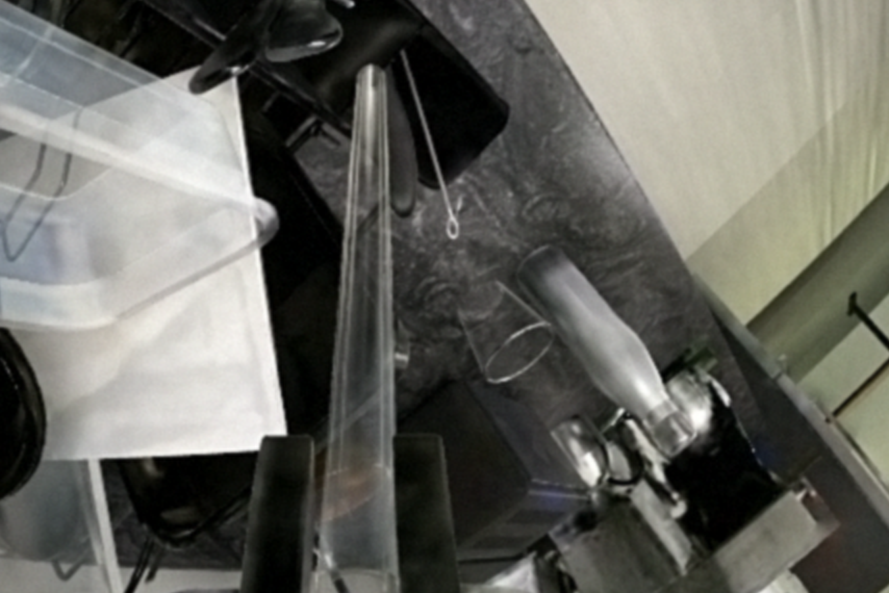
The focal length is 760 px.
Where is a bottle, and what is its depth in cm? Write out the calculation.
Position in the image: (570, 295)
Endpoints: (584, 371), (630, 330)
Size in pixels = √((630 - 584)² + (371 - 330)²) = 62 px
Actual size ≈ 6.3 cm
Distance from the camera = focal length · actual size / size in pixels = 760 · 6.3 / 62 = 77.2 cm
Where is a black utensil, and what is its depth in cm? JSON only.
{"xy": [247, 41], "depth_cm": 20.1}
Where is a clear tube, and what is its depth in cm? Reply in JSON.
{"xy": [362, 543], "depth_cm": 8.4}
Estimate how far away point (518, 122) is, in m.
0.65
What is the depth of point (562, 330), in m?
0.77
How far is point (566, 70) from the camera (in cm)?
62.7
